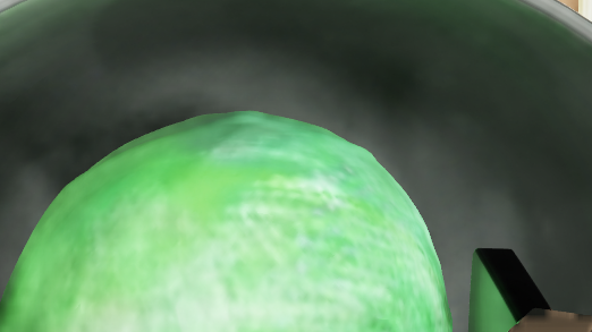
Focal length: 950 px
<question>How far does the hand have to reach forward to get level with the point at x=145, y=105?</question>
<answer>1.5 centimetres forward.</answer>
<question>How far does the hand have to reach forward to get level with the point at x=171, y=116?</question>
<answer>1.7 centimetres forward.</answer>
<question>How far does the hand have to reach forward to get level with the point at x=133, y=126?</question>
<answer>1.6 centimetres forward.</answer>
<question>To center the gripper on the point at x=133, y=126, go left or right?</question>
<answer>Going by the photo, left.</answer>
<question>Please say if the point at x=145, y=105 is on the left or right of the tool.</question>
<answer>Left, that's it.</answer>
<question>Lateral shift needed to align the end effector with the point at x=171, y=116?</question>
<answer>Should be 1.1 centimetres left.</answer>
